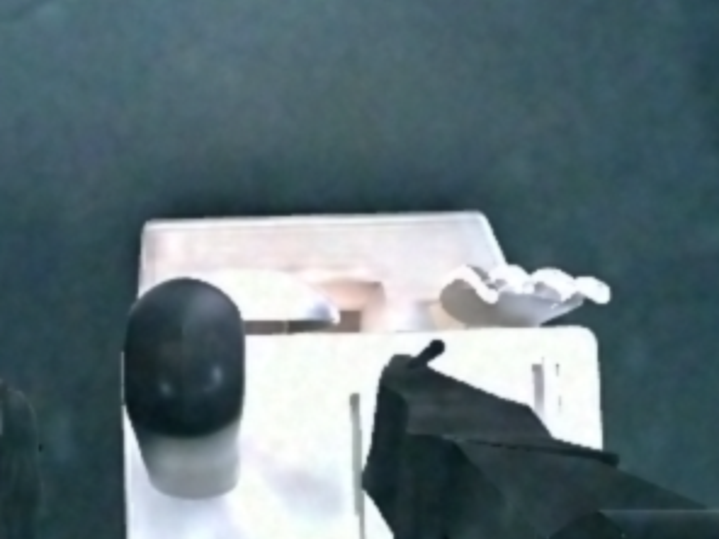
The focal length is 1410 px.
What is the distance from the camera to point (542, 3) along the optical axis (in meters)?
0.296

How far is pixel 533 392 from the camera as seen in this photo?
0.208m

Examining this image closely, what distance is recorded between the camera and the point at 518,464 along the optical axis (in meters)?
0.119

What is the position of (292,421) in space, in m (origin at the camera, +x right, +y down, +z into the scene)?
(-0.010, 0.022, 0.205)

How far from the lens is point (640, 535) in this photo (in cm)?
8.5

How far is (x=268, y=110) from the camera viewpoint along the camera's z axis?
30.0 cm

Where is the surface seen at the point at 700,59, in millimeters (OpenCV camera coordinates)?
(71, -44, 305)

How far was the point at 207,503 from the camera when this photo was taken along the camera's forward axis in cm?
20.2

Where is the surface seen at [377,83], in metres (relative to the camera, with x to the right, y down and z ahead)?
(0.004, -0.039, 0.300)

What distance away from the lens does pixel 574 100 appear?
1.003 ft

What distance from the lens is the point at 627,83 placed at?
30.5cm

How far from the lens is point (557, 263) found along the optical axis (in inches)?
12.64

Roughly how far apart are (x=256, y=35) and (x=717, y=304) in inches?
4.82

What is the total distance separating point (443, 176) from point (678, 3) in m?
0.059
